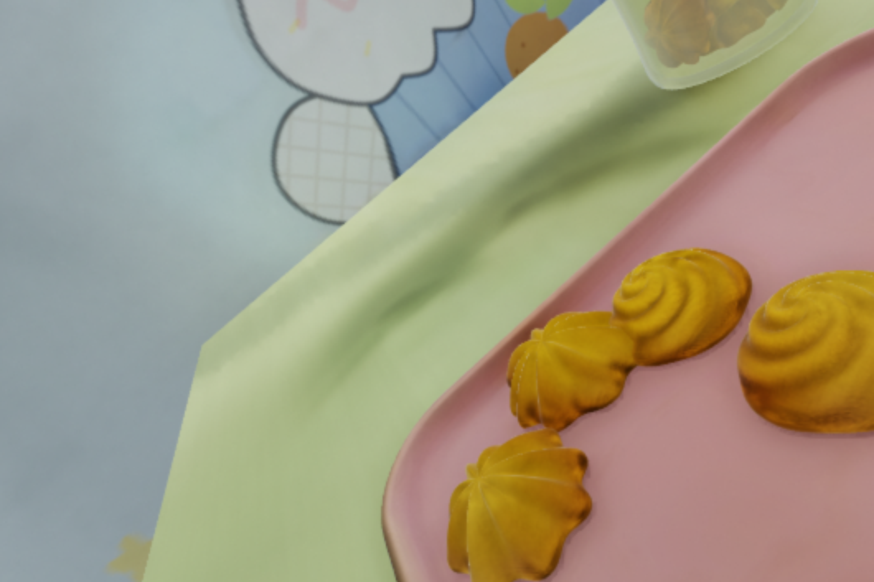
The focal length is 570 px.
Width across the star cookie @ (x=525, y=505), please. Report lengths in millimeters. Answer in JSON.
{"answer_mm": 29}

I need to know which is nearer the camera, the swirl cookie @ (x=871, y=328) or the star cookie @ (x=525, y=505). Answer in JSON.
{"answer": "swirl cookie"}

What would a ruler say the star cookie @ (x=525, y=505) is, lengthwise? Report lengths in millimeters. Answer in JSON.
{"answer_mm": 42}

